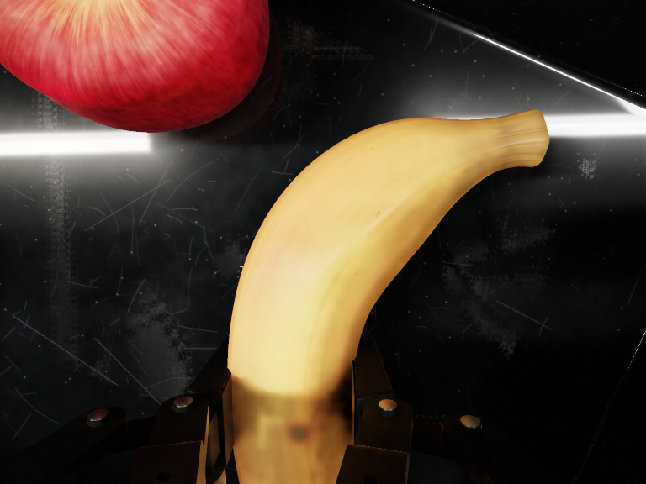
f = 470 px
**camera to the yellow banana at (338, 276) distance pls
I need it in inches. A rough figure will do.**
about 5 in

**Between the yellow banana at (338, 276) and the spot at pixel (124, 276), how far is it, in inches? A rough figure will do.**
about 4 in

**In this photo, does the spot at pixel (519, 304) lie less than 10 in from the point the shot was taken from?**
yes

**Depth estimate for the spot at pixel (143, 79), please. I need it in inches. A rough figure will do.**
about 4 in

